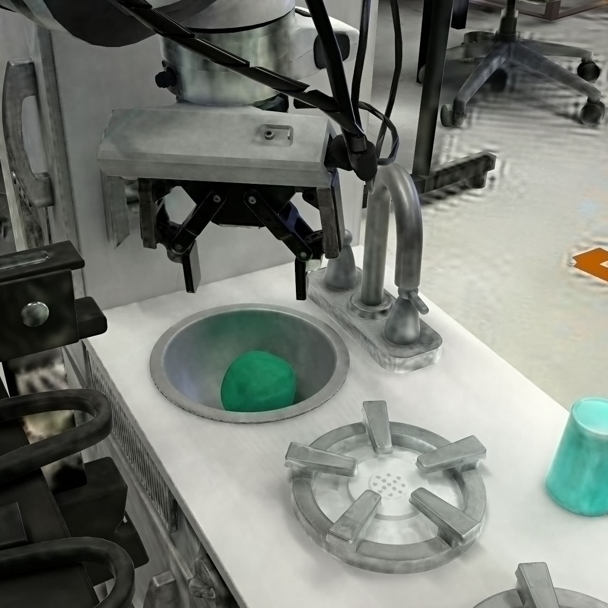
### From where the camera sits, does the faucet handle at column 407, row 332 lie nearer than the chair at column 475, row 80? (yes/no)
yes

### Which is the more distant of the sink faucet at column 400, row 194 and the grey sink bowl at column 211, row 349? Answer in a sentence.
The grey sink bowl is farther.

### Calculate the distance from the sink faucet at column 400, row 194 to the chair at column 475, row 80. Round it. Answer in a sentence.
It comes to 1.95 m.

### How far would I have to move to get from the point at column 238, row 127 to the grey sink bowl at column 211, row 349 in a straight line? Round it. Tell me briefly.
0.31 m

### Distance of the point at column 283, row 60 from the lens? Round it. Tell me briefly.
About 0.53 m.

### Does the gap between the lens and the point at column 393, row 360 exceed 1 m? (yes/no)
no

